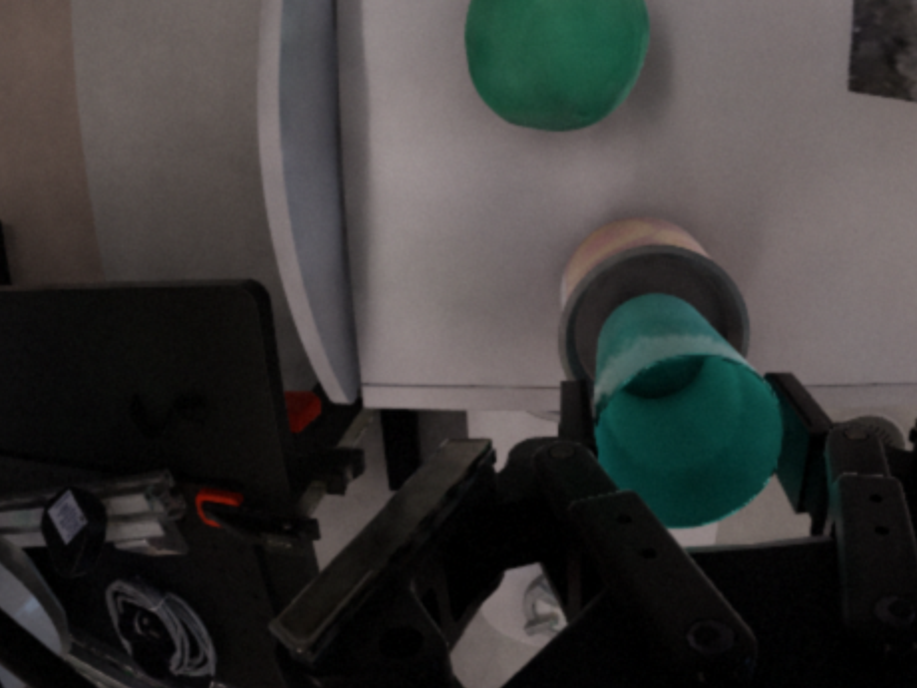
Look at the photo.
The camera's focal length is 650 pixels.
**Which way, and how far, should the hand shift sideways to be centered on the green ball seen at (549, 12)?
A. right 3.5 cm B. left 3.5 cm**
B

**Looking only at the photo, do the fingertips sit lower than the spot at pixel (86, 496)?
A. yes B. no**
B

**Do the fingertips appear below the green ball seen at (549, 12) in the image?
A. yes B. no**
A

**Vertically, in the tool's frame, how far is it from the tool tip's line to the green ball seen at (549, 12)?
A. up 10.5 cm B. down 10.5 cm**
A

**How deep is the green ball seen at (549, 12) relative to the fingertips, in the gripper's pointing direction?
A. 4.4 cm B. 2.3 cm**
A

